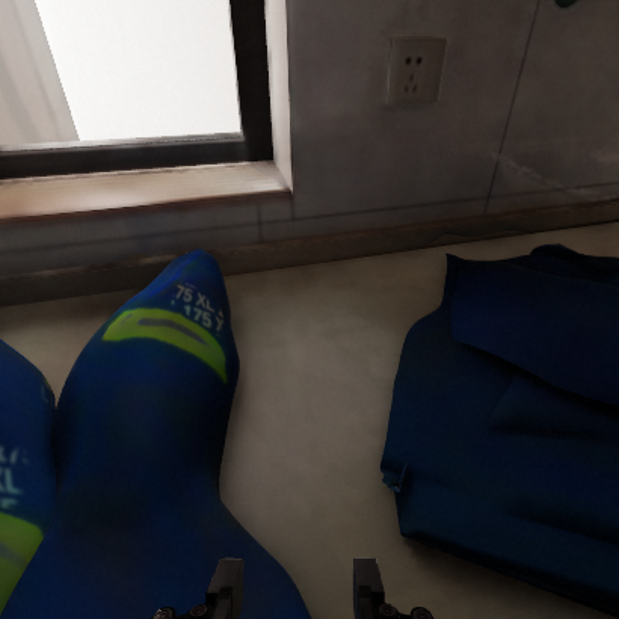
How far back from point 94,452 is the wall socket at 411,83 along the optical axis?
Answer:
about 219 millimetres
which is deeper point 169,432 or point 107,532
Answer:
point 169,432
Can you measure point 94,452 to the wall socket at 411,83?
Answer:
about 582 millimetres
